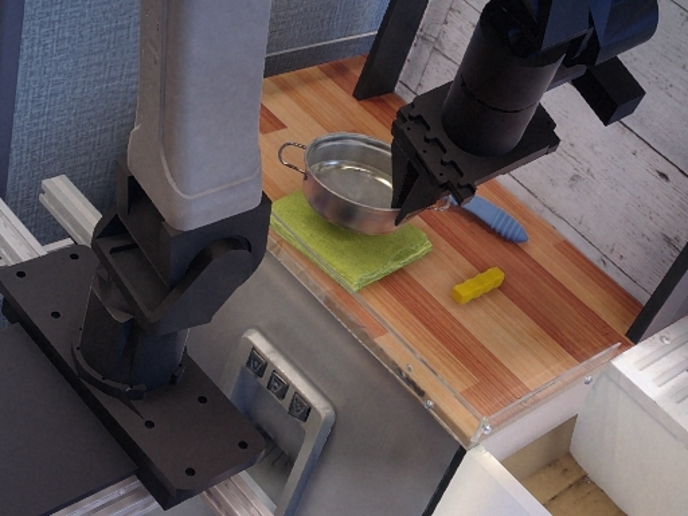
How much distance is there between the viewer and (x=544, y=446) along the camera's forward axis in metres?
0.954

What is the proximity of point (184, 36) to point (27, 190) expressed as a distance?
0.477 m

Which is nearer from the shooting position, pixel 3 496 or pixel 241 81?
pixel 241 81

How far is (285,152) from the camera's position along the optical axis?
101.2 centimetres

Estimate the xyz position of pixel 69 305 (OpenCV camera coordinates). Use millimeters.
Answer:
(-173, 30, 775)

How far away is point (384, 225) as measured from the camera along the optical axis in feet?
2.955

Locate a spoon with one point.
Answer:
(515, 231)

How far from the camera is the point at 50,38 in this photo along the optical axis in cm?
92.6

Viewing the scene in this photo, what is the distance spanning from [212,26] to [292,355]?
443 millimetres

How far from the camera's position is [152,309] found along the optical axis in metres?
0.696

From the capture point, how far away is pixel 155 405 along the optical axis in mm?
735

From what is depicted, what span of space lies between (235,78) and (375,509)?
17.97 inches

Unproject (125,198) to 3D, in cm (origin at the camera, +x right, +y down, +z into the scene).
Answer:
(-12.2, -3.3, 68.9)

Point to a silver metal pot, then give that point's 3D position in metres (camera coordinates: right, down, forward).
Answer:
(364, 190), at (0.016, -0.052, 0.952)

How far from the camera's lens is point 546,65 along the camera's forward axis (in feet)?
2.411

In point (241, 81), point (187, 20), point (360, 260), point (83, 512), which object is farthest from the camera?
point (360, 260)

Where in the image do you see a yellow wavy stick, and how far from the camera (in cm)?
[460,290], 92.7 cm

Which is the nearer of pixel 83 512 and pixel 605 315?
pixel 83 512

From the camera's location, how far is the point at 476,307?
36.85 inches

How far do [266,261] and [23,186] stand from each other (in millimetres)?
212
